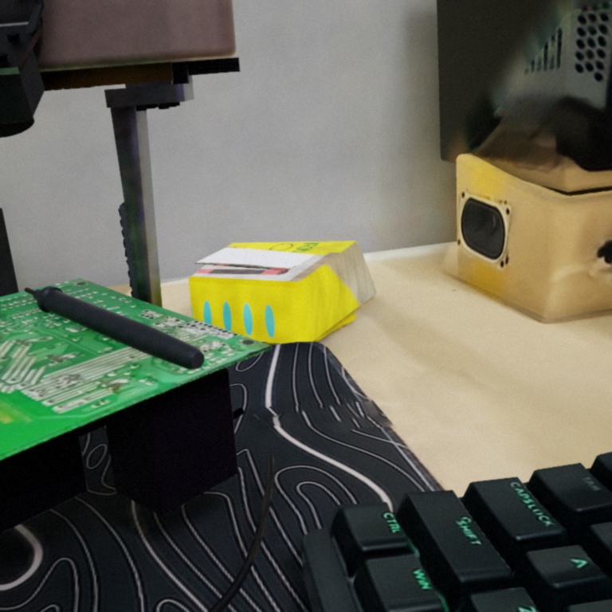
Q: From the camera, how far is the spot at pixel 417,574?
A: 6.9 inches.
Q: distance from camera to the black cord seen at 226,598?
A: 7.0 inches.
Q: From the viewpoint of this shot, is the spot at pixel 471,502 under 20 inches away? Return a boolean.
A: True
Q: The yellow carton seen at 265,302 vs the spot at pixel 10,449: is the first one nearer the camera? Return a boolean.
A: False
